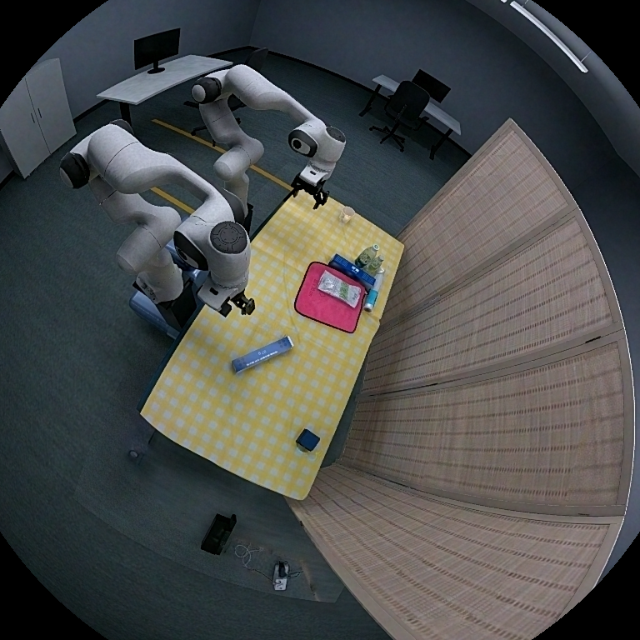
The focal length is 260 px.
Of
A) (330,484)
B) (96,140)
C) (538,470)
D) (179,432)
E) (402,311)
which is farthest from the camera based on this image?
(402,311)

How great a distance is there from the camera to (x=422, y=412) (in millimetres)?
1112

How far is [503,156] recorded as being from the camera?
79.9cm

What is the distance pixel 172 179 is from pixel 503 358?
44.45 inches

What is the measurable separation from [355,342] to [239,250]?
815 mm

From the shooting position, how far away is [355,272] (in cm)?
124.8

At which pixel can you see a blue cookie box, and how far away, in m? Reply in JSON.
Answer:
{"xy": [280, 346], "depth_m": 1.009}

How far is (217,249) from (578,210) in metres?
1.123

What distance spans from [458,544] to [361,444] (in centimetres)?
105.7

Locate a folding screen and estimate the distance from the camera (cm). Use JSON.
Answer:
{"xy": [518, 355], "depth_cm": 72.4}

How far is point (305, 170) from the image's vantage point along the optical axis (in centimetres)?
76.2

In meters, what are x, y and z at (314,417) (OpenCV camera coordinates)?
(-0.022, 0.390, 1.003)

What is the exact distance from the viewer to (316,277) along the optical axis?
47.72 inches

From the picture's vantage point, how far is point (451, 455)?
2.695 feet

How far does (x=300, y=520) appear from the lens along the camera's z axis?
839 mm

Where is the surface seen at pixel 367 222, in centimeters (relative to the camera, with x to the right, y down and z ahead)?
(28.1, -57.4, 146.0)

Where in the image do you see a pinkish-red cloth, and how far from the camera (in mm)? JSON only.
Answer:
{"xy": [307, 302], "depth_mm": 1157}

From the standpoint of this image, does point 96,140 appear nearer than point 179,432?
Yes

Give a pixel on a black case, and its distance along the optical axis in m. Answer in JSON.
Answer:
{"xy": [219, 527], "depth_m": 1.185}

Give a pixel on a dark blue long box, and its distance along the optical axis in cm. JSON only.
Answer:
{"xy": [338, 260], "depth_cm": 123.9}

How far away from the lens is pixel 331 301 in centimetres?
119.6

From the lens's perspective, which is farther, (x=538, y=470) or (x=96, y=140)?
(x=538, y=470)
